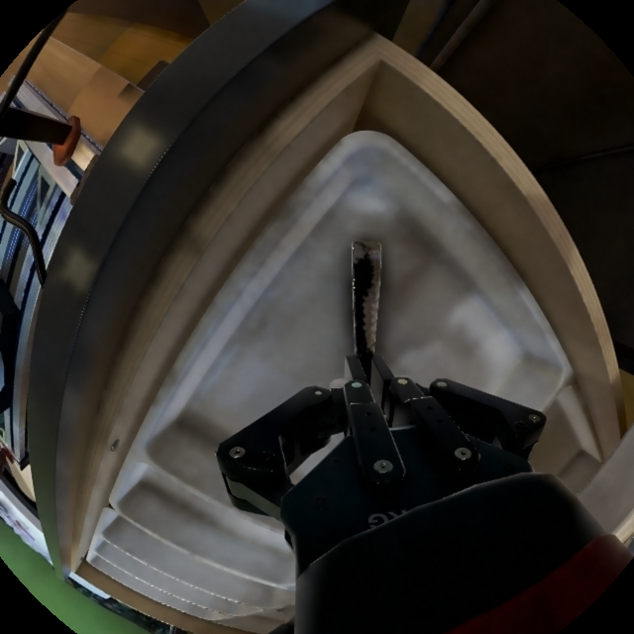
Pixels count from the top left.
Distance of the spot at pixel (x=298, y=249) from the lens? Report lengths in centimeters. Reply in plain English.
Seen from the camera, the spot at pixel (x=298, y=249) lies at a depth of 15.5 cm.
How far back from the lens is the spot at pixel (x=438, y=492)? Report lengths in centimeters. Reply in plain English.
The distance between the camera and the spot at pixel (x=438, y=492) comes out to 6.1 cm.
For this image, determine the depth of the spot at pixel (x=248, y=221). Report lengths in centimeters. Reply in plain English.
In this image, the depth of the spot at pixel (x=248, y=221) is roughly 9.7 cm.
Figure out whether the spot at pixel (x=198, y=591) or the spot at pixel (x=517, y=161) is nearer the camera. Reply in plain English.
For the spot at pixel (x=517, y=161) versus the spot at pixel (x=198, y=591), closer to the camera is the spot at pixel (x=517, y=161).
What distance separates the spot at pixel (x=438, y=492) from the spot at pixel (x=298, y=249)? Report lengths in centimeters. Reply in plain English.
distance from the spot at pixel (x=438, y=492) to the spot at pixel (x=298, y=249) is roughly 13.7 cm
Tell me how far into the scene the spot at pixel (x=343, y=288) sits, measured from the camera. Report lengths in centimeters. Reply in plain English.
The camera sees the spot at pixel (x=343, y=288) at a depth of 16.9 cm.
What distance is the spot at pixel (x=334, y=172) from the camera at? Report lengths in centimeters. Reply in plain English.
From the lens, the spot at pixel (x=334, y=172) is about 11.0 cm away.
Find the real distance, not the image one, between the spot at pixel (x=517, y=161) and the spot at pixel (x=198, y=591). Report lengths in centimeters. Reply in plain English.
The segment joining the spot at pixel (x=517, y=161) and the spot at pixel (x=198, y=591) has a length of 63.2 cm.
